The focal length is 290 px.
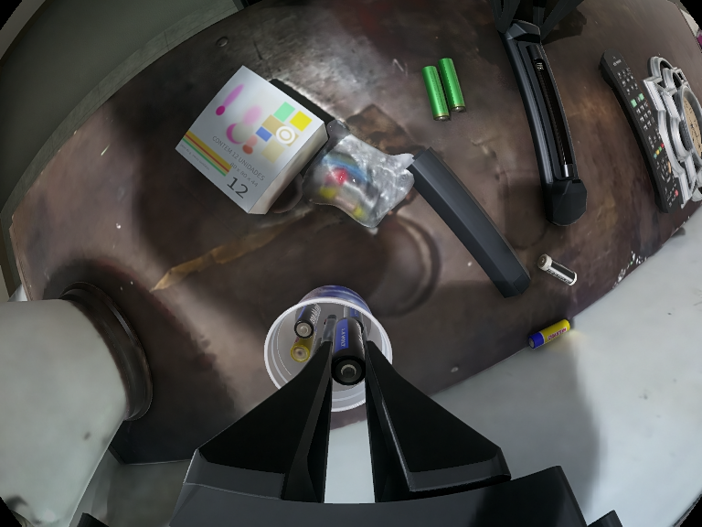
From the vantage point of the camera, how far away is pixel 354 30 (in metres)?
0.21

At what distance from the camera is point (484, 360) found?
0.25m

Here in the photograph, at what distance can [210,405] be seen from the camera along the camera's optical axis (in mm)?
260

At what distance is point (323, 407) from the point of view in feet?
0.31

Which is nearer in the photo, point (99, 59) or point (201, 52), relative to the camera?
point (201, 52)

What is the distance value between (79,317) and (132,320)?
0.207 feet

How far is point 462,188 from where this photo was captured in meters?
0.22

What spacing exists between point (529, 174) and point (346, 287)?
0.20 m

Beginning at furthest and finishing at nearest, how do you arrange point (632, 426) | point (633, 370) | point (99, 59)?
point (99, 59), point (633, 370), point (632, 426)

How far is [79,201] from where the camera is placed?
0.23 metres

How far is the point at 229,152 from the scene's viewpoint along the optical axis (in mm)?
181

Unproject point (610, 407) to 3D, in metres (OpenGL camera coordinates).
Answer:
(0.186, -0.103, -0.130)

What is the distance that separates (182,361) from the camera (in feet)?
0.83

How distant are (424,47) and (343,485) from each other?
38.6 centimetres

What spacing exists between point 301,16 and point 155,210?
23.1 centimetres

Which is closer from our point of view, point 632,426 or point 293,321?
point 632,426

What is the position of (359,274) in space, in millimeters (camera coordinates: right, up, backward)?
(7, -9, -240)

